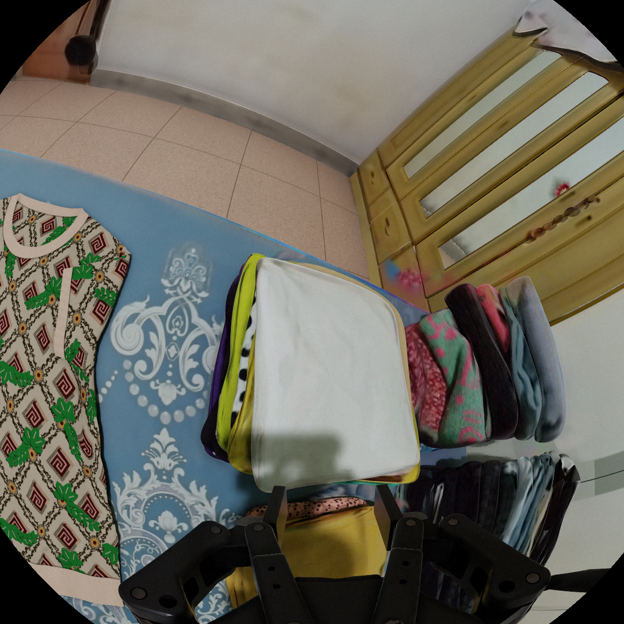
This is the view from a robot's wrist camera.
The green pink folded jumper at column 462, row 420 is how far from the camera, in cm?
About 41.6 cm.
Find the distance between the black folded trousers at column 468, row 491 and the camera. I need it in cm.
About 36.0 cm.
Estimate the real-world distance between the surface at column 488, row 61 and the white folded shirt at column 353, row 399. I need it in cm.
About 182.7 cm.
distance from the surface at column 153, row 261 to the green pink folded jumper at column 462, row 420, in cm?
About 61.7 cm.
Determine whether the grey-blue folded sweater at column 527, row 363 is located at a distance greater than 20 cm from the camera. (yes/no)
Yes.
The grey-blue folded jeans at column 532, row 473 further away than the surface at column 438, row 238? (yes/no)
No.
